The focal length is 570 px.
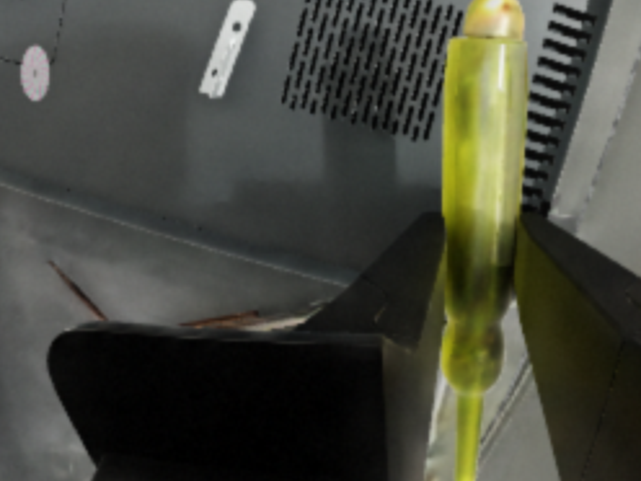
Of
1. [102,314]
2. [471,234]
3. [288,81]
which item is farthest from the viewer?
[102,314]

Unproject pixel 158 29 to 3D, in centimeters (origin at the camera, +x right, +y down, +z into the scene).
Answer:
(-4.5, -5.5, 14.3)

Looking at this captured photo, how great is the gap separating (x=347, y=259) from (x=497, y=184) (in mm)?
66

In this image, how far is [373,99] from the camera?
14.0 cm

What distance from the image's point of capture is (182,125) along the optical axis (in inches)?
5.93

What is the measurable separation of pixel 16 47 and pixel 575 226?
0.187m

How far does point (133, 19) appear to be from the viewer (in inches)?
5.65

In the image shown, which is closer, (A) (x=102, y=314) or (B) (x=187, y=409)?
(B) (x=187, y=409)

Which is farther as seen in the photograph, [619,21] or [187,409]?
[619,21]

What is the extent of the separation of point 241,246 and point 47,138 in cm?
6.9

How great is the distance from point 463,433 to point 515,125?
0.069 m

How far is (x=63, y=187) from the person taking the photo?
16.3cm

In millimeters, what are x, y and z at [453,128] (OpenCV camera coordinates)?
(23, -19, 95)

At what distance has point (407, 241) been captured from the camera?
9.1cm

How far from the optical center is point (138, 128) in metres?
0.153

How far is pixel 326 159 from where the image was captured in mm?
147

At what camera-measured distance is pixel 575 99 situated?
0.434 feet
